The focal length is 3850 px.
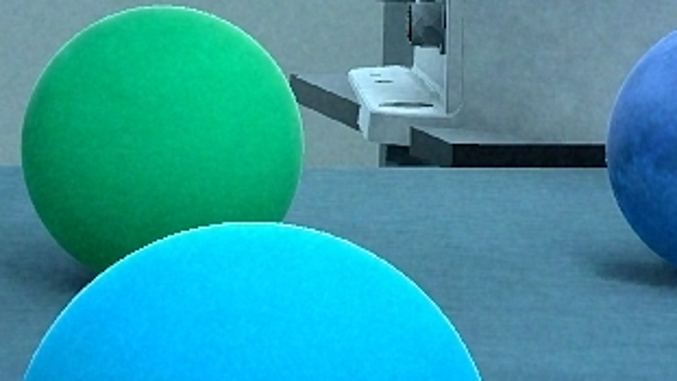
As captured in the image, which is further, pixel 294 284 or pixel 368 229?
pixel 368 229

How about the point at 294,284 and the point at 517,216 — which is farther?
the point at 517,216

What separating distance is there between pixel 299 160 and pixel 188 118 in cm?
3.4

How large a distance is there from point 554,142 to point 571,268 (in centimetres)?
21.1

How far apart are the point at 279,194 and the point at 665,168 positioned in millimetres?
89

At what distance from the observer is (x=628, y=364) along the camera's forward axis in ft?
2.52

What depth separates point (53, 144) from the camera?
2.745 feet

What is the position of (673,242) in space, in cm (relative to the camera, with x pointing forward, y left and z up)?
(87.6, -7.6, -1.2)

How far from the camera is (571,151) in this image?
110.7 centimetres

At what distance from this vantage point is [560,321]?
0.82 metres

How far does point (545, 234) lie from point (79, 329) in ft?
1.60

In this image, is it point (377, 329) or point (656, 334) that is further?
point (656, 334)

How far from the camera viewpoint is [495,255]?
0.92 m

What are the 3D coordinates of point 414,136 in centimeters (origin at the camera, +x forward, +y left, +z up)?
(113.8, -2.3, 1.6)

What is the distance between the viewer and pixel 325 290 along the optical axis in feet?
1.56

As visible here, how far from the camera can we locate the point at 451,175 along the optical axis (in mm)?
1077

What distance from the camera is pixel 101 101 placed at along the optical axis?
0.83 m
